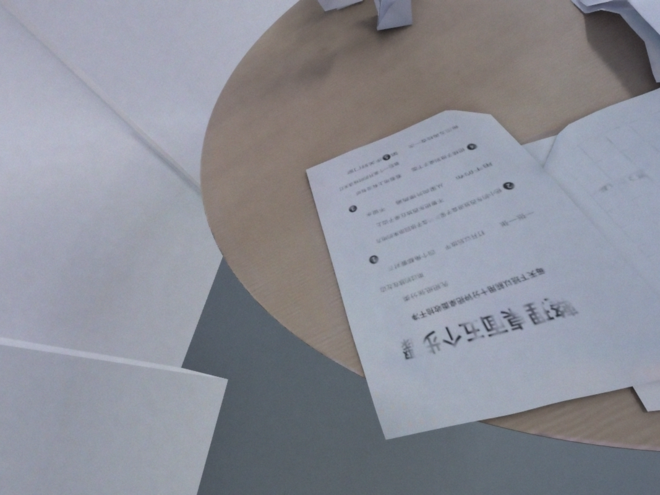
Q: As seen in the photo, which lies farther from the camera: pixel x=406, y=369 or pixel x=626, y=1?
A: pixel x=626, y=1
Q: Estimate how far pixel x=576, y=252 lies from the white printed instruction sheet at x=515, y=268 in the physical scene. In millimeters, please.
A: about 44 mm
Q: Has the white printed instruction sheet at x=515, y=268 got more than 460 mm of space between it and the camera? Return a boolean.
A: false
Q: What distance is pixel x=282, y=54 from the camera at (millimeters)?
A: about 511 mm
Q: Now find how far pixel x=442, y=383 is from pixel x=282, y=54. In millimeters, please.
A: about 548 mm
Q: Compared with pixel x=520, y=359, is pixel x=377, y=124 closer to the camera? Return a boolean.
A: false
Q: how far is it pixel x=520, y=359 to pixel x=406, y=369
In millimeters, please.
A: about 77 mm
Q: how far away is pixel x=442, y=383 from the camera in this shot
In millimeters, please.
A: about 216 mm
